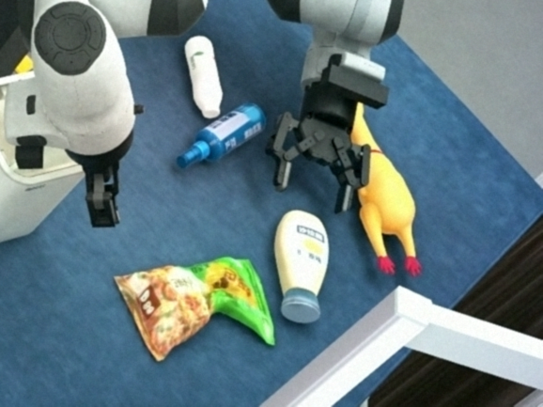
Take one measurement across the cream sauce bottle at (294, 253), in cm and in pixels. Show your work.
Real span: about 7.2 cm
Edge pixels: (275, 253), (327, 253)
Span in pixels = 327 - 275 = 52 px
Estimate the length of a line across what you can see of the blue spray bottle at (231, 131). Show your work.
Real span: about 4.3 cm
Edge pixels: (222, 117), (239, 144)
Span in pixels = sqrt((239 - 222)^2 + (144 - 117)^2) = 32 px
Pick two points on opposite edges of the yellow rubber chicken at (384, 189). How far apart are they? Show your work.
Real span: about 6.5 cm
Edge pixels: (359, 192), (406, 187)
Span in pixels = sqrt((406 - 359)^2 + (192 - 187)^2) = 47 px
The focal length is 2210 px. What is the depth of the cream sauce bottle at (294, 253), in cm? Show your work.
Distance from the camera = focal length * real span / span in pixels = 2210 * 7.2 / 52 = 306.0 cm
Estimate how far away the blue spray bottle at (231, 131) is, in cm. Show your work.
Distance from the camera = focal length * real span / span in pixels = 2210 * 4.3 / 32 = 297.0 cm
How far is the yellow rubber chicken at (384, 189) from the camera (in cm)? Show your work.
Distance from the camera = focal length * real span / span in pixels = 2210 * 6.5 / 47 = 305.6 cm
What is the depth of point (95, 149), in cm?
220.2
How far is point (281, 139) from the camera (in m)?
2.911
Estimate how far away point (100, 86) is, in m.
2.096
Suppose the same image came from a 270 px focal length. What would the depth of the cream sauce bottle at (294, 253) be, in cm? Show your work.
Distance from the camera = focal length * real span / span in pixels = 270 * 7.2 / 52 = 37.4 cm
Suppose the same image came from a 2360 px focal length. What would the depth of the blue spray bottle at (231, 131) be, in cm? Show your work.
Distance from the camera = focal length * real span / span in pixels = 2360 * 4.3 / 32 = 317.1 cm
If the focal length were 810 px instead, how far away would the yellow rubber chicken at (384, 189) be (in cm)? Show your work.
Distance from the camera = focal length * real span / span in pixels = 810 * 6.5 / 47 = 112.0 cm
